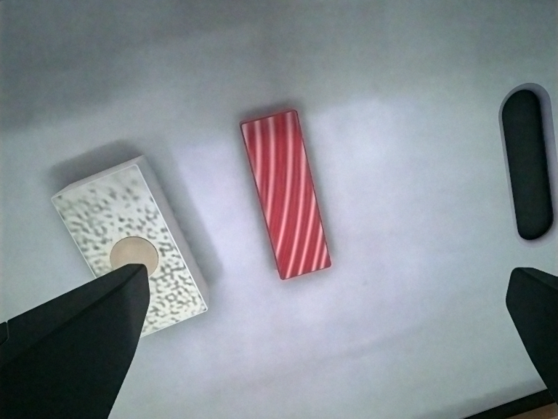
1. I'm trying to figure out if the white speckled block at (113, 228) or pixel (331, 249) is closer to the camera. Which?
Going with the white speckled block at (113, 228).
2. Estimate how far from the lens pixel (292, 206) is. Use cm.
Looks like 20.0 cm.
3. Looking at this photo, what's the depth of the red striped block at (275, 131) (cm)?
The camera is 18.9 cm from the red striped block at (275, 131).
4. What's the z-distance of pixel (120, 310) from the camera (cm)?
Its depth is about 9.0 cm.
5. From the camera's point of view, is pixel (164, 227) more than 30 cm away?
No
